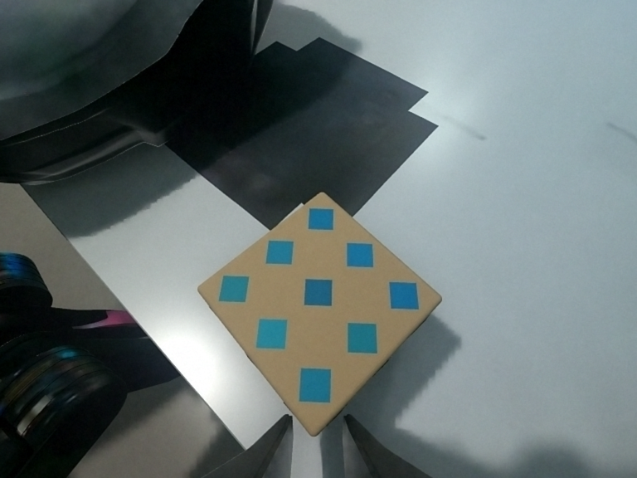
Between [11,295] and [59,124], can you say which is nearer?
[59,124]

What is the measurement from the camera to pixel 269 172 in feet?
0.660

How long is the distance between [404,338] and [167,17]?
17.6 centimetres

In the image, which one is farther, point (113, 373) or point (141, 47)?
point (113, 373)

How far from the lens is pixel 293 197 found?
19.2cm

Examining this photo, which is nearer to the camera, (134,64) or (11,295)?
(134,64)

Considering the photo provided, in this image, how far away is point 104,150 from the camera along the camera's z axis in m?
0.190

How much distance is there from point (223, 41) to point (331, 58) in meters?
0.096

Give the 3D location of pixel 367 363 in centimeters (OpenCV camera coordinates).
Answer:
(1.4, 3.6, 9.5)

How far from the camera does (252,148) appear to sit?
0.691 ft

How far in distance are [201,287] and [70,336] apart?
0.517 m

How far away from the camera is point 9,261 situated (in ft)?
1.395

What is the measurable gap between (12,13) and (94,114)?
0.045m

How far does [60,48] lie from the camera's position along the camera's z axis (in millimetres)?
134

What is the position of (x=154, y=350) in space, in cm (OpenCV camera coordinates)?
(-25.8, 17.5, 51.2)

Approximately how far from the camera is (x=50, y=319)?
1.430ft

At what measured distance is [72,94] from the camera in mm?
144
